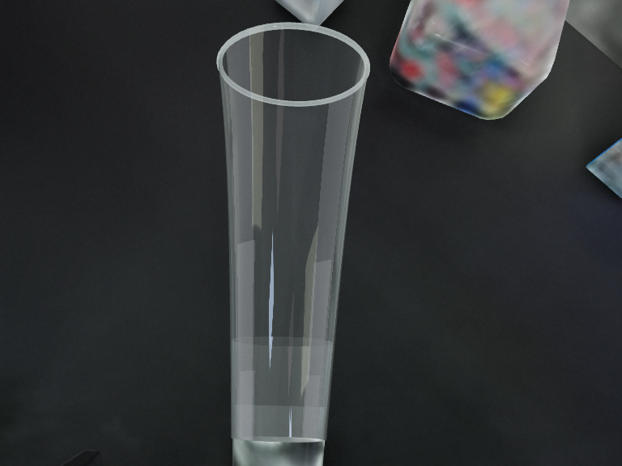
[request] Can you estimate how far the point at 502,57 is from the clear drinking glass at 280,217?
(1) 0.089 m (2) 0.048 m (3) 0.163 m
[reply] 1
[request] please estimate depth for the clear drinking glass at 280,217
(1) 0.076 m (2) 0.163 m (3) 0.346 m (4) 0.036 m
[reply] 2
[request] Which has the larger depth value, the point at 605,178 or the point at 316,454?
(1) the point at 316,454 (2) the point at 605,178
[reply] 2
[request] The point at 316,454 to the point at 306,452, how far? In meters, please.
[reply] 0.004 m
[request] what depth is the point at 502,57 at
(1) 0.277 m (2) 0.191 m
[reply] 2
[request] If I'm looking through this camera, how far away is the point at 533,11?
(1) 0.194 m (2) 0.319 m
[reply] 1
[request] Need depth of the point at 521,79 from the camera.
(1) 0.317 m (2) 0.195 m
[reply] 2
